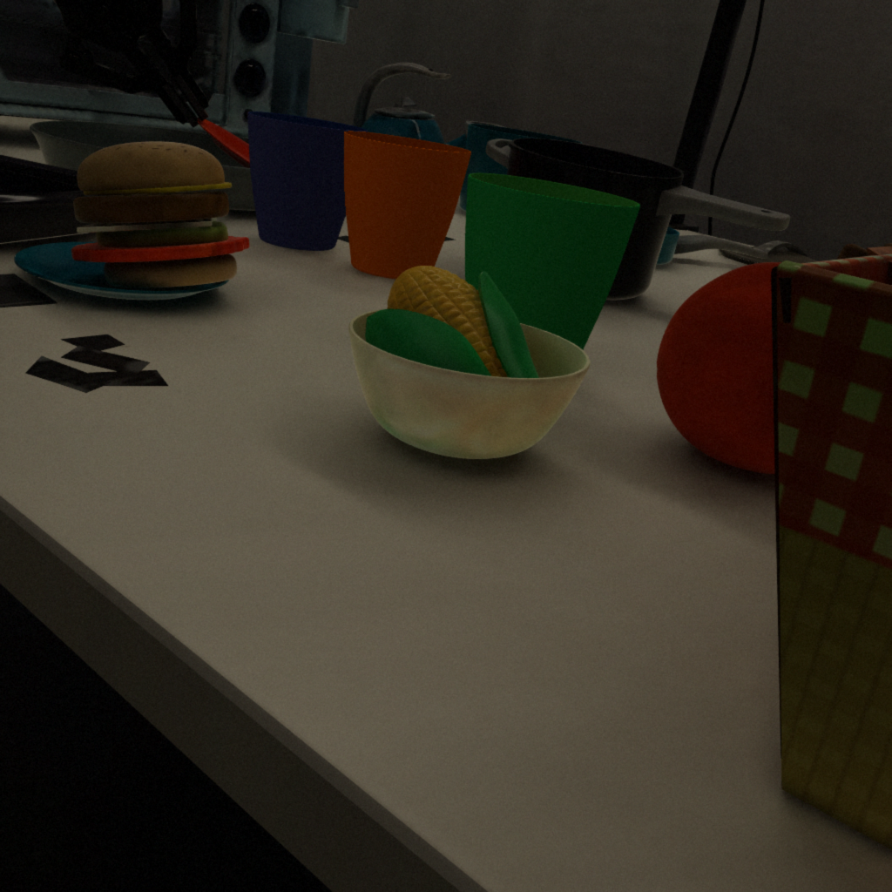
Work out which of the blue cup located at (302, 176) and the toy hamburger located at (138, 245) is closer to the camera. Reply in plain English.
The nearer one is the toy hamburger.
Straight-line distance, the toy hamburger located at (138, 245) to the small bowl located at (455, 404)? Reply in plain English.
Around 8.3 inches.
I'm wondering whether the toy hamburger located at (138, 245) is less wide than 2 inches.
No.
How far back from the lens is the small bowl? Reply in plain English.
About 11.3 inches.
